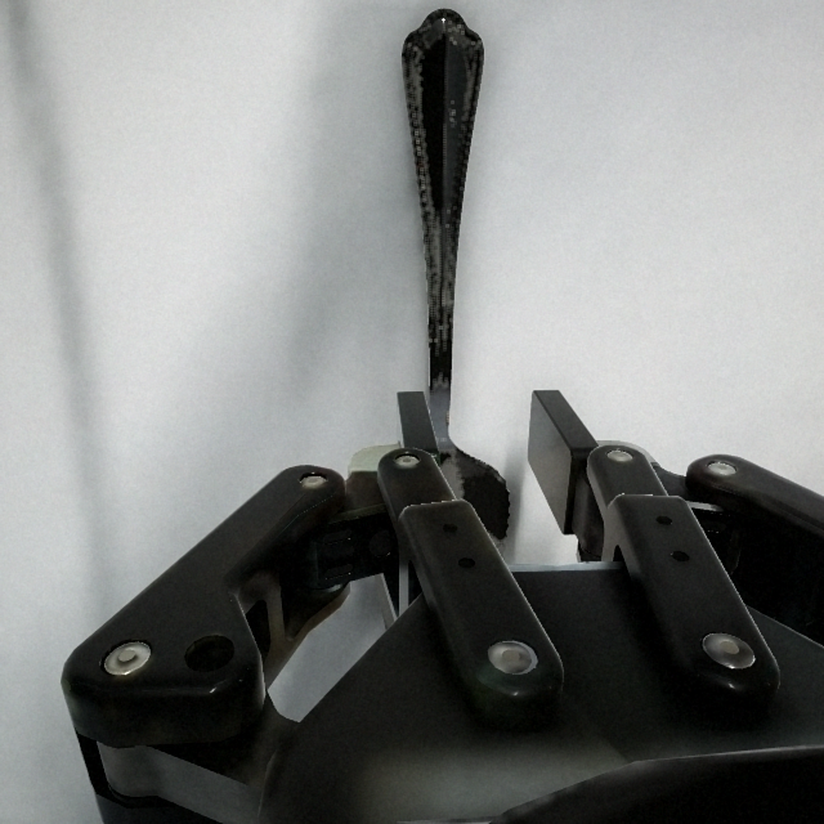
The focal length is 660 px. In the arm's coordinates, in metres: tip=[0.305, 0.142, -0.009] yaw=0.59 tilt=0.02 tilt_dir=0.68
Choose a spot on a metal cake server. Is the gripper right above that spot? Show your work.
Metal cake server: pixel (442, 39)
Spot straight below the gripper: (459, 387)
Offset right in the image ≈ -0.008 m
Offset up in the image ≈ 0.093 m
Image right, in the arm's axes = (cos(yaw), sin(yaw)) = (cos(0.59), sin(0.59)) = (0.831, 0.556)
Image up, in the arm's axes = (-sin(yaw), cos(yaw)) = (-0.556, 0.831)
Move = offset right × image right + offset up × image up = -0.008 × (0.831, 0.556) + 0.093 × (-0.556, 0.831) = (-0.058, 0.073) m
Goal = tip + move = (0.305, 0.142) + (-0.058, 0.073) = (0.247, 0.215) m
Distance to move = √((-0.058)² + 0.073²) = 0.093 m
Lined up (within 0.02 m)? 0.093 ≥ 0.02, so no
